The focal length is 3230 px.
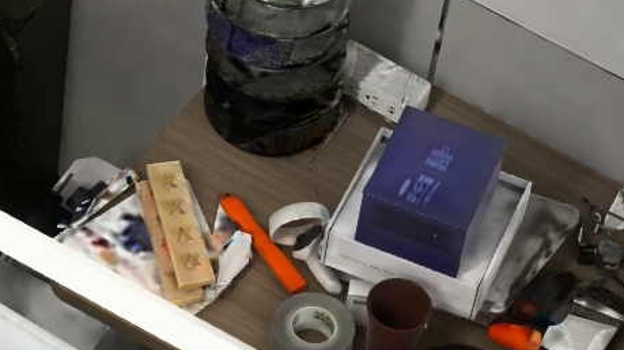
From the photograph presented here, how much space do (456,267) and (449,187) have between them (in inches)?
4.38

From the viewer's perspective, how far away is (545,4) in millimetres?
4583

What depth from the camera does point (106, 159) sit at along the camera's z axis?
17.780 ft

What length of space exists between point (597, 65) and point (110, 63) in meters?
0.963

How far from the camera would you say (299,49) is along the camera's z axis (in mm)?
4547

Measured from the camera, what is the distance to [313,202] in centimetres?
452.8

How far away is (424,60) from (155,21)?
0.511 meters

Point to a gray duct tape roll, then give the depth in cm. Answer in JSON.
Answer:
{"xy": [292, 349], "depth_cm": 441.6}

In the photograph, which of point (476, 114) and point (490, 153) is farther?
point (476, 114)

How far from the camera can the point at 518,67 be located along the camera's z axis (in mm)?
4704

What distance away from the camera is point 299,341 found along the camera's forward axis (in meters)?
4.426

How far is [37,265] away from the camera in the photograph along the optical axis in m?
3.125

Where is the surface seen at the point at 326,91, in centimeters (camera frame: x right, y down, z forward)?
(2.2, -12.1, 468.1)

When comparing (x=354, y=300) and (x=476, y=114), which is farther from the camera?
(x=476, y=114)

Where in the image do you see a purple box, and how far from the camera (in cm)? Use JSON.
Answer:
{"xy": [454, 193], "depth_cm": 435.9}

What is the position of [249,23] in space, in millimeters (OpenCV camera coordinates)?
(-87, -210, 4476)

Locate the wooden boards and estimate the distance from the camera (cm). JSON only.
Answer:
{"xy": [196, 270], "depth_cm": 448.5}

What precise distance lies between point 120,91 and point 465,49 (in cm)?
75.8

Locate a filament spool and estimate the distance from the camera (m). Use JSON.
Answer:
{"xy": [216, 54], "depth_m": 4.617}

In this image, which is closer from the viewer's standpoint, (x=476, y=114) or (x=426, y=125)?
(x=426, y=125)

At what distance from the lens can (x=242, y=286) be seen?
4533 millimetres
